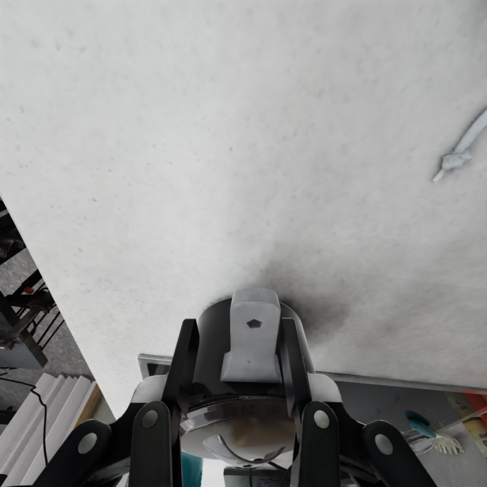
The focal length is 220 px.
Relative to my fingertips, how far to the side is the surface at <284, 208>?
Right by 1.2 in
4 in forward along the gripper axis — would that still leave it short of the surface at <405, 378>? Reply YES or NO.
NO
How far forward is the surface at <284, 208>, measured from the fingertips along where the gripper points?
Around 2.3 in
How far off are the gripper fingertips from the surface at <132, 14>?
Around 6.1 in
What's the horizontal offset of the surface at <405, 378> from the tool tip in this view?
Right by 8.3 in
